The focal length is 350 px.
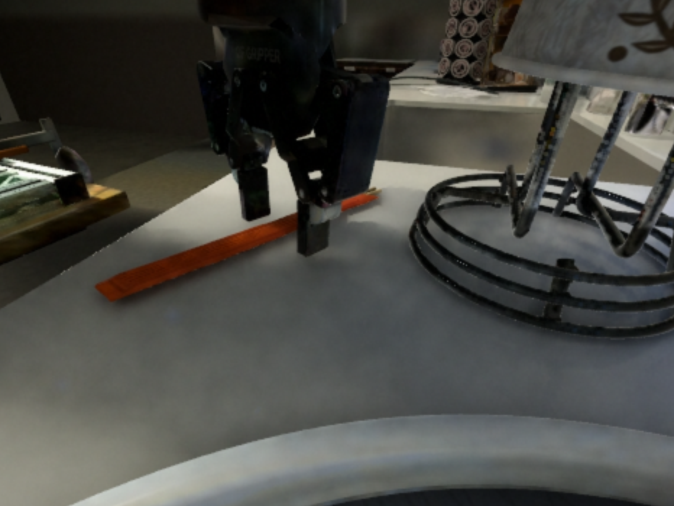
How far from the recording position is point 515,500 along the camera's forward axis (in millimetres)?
91

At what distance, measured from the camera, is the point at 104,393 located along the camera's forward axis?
136mm

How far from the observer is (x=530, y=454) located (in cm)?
9.3

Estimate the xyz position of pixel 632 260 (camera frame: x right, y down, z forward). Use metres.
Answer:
(0.197, 0.006, 0.238)

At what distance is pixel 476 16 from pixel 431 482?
1421 mm

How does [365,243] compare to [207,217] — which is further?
[207,217]

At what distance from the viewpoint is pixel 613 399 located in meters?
0.14

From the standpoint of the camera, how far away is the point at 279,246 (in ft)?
0.79

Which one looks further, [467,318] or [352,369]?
[467,318]

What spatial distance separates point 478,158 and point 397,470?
952 mm

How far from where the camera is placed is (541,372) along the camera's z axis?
0.15m

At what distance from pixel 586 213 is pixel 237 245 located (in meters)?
0.22

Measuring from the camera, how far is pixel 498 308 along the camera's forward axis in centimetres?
18.4

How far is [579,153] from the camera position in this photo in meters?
0.72

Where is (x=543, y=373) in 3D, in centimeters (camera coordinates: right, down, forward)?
(8.9, 5.3, 15.3)

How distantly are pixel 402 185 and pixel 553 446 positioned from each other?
11.24 inches

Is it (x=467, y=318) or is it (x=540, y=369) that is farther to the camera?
(x=467, y=318)
